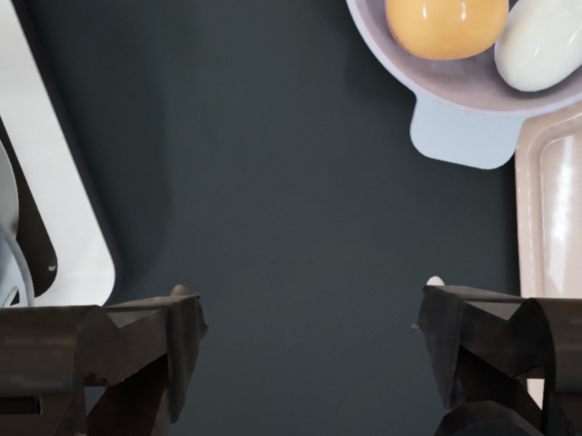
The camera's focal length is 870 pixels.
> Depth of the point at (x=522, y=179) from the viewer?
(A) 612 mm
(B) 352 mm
(B)
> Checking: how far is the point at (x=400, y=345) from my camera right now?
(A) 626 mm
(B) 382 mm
(B)
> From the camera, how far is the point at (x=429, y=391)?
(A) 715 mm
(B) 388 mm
(B)
